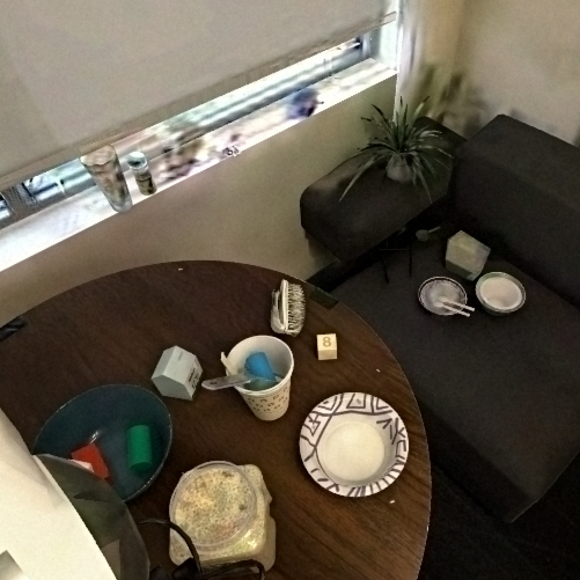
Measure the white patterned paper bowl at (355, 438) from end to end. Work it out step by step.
Actual size ~ 14.9 cm
Opposite edges: (299, 444), (408, 444)
Size in the image = 408 - 299 = 109 px
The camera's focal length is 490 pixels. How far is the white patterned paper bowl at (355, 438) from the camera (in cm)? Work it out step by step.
Distance from the camera = focal length * actual size / size in the image = 490 * 14.9 / 109 = 67.0 cm
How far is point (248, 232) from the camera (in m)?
1.686
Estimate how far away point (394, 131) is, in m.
1.719
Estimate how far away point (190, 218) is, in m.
1.468
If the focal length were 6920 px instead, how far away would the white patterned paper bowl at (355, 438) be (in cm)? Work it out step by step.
Distance from the camera = focal length * actual size / size in the image = 6920 * 14.9 / 109 = 945.9 cm
